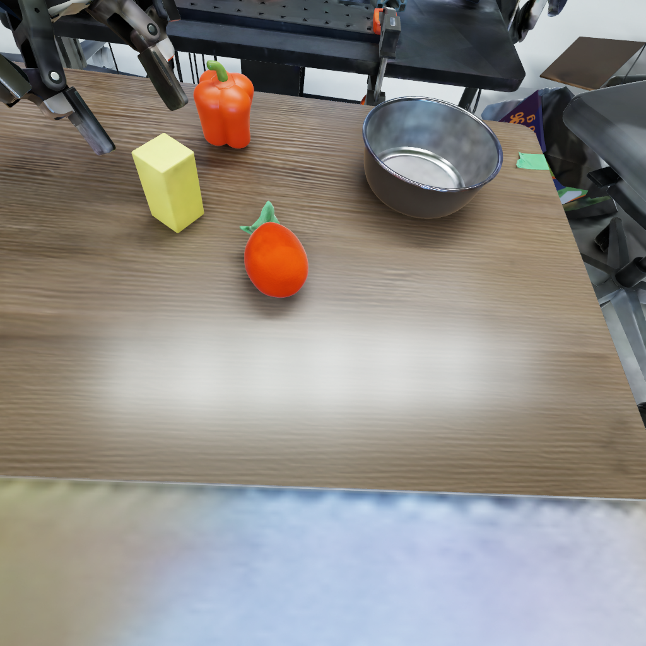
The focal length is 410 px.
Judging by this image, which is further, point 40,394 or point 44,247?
point 44,247

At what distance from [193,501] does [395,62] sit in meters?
0.513

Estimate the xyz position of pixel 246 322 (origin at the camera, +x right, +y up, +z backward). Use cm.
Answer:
(-5.4, 0.0, -29.1)

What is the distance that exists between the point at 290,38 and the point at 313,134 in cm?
16.1

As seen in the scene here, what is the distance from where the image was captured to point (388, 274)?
1.072ft

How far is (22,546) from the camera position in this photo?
0.349 feet

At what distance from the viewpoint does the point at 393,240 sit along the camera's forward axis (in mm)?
345

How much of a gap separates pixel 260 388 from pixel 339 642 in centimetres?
17.4

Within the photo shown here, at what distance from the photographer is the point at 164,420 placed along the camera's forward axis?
251mm

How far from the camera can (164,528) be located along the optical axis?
0.112 metres

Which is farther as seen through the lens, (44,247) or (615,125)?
(615,125)

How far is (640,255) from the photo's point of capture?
138.7 centimetres

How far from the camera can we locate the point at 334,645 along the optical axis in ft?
0.343

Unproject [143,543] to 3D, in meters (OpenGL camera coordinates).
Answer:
(-0.048, -0.059, -0.110)

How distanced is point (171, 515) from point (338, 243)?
0.845 feet

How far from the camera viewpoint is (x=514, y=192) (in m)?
0.394

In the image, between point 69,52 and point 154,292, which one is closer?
point 154,292
